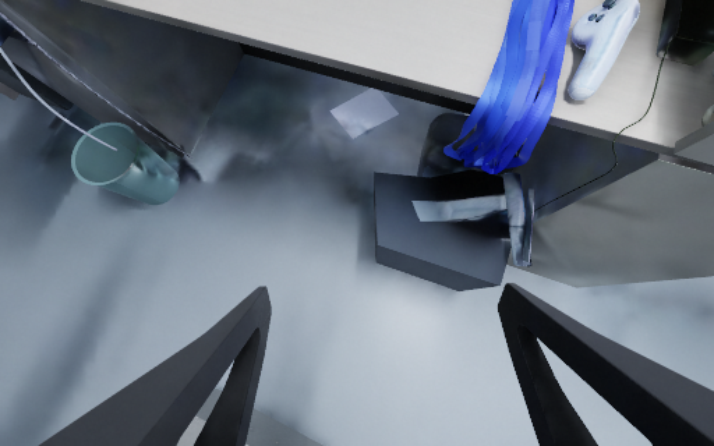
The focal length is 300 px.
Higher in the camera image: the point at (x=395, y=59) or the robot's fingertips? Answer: the point at (x=395, y=59)
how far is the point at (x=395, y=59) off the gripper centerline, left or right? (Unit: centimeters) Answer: 4.2 cm right
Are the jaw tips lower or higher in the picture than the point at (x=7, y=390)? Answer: higher
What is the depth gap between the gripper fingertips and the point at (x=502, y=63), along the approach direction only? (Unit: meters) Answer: 0.367 m
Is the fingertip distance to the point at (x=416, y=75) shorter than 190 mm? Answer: no
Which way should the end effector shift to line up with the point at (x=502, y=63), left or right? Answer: right
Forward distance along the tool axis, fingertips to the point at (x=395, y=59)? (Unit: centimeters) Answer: 39.0 cm
